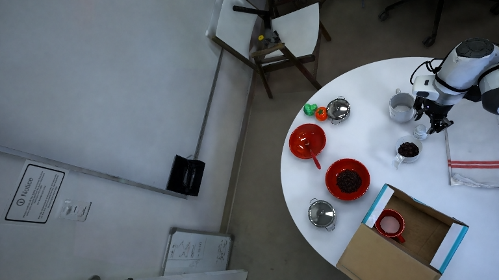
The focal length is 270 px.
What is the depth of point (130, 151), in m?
1.317
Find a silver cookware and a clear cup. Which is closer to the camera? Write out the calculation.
Silver cookware: pixel (340, 109), depth ≈ 115.7 cm
Clear cup: pixel (396, 163), depth ≈ 97.6 cm
Depths: 97.6 < 115.7
Closer: clear cup
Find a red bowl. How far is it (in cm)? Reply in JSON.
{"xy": [331, 172], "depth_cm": 109.1}
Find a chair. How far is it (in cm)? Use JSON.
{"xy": [306, 28], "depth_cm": 189.7}
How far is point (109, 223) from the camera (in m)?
1.235
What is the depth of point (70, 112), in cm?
107.5
